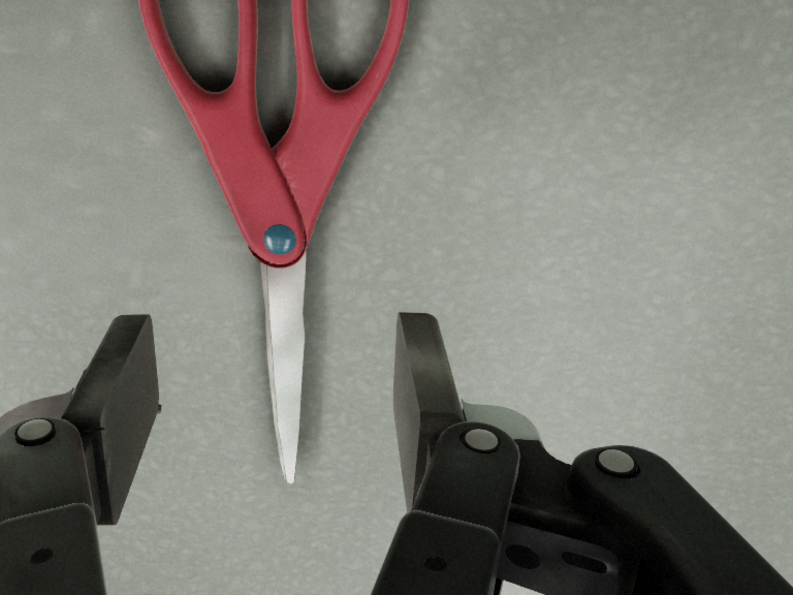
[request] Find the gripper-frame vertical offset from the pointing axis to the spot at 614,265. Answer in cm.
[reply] 1.6 down
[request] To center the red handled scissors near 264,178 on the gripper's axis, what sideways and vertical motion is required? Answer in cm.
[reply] 0.6 to the left; 1.5 up
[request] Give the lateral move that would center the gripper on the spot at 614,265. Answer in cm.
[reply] 10.0 to the right
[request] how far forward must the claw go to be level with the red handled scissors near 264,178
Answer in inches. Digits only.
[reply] 2.8
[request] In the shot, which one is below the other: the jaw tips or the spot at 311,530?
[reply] The spot at 311,530.
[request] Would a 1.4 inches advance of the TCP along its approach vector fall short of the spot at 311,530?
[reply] Yes.
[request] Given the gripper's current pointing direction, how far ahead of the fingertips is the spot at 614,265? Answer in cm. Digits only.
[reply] 8.0
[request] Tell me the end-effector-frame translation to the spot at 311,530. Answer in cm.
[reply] 0.7 to the right; 12.3 down; 8.1 forward
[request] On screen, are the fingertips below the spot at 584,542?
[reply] No.
